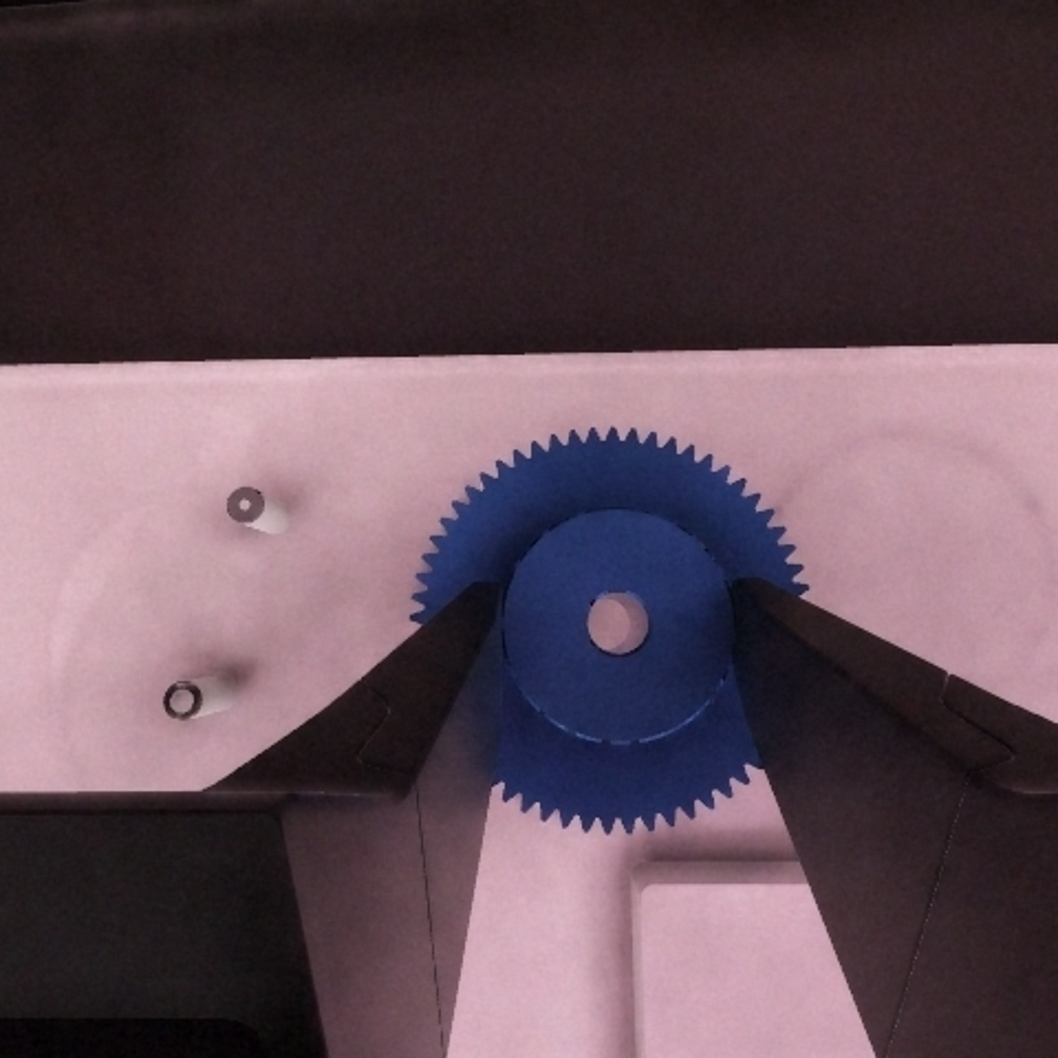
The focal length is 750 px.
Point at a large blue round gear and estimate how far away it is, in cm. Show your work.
Pixel: (567, 530)
Opposite edges: (532, 441), (713, 808)
Apparent size = √((713 − 532)² + (808 − 441)²) = 409 px
Physical size ≈ 6.2 cm
Distance from the camera = focal length × physical size / apparent size = 750 × 6.2 / 409 = 11.4 cm
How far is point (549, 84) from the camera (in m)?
0.18
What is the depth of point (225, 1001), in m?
0.04
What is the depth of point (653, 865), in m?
0.16
